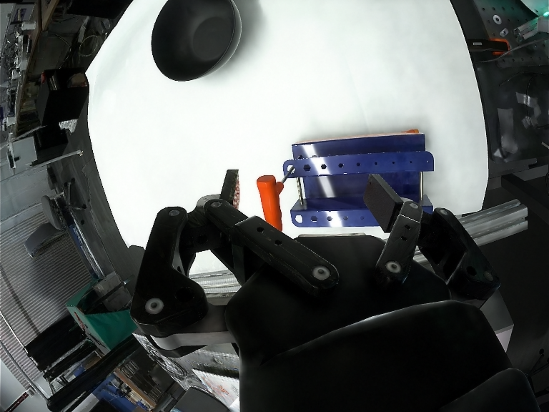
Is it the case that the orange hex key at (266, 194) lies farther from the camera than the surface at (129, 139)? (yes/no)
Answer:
no
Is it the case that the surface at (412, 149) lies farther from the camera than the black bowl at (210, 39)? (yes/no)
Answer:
no
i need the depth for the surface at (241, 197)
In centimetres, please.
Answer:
44.8cm, roughly.
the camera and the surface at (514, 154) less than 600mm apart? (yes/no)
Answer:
yes
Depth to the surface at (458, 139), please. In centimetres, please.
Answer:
26.4cm from the camera.
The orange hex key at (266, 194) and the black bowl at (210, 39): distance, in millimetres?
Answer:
~314mm
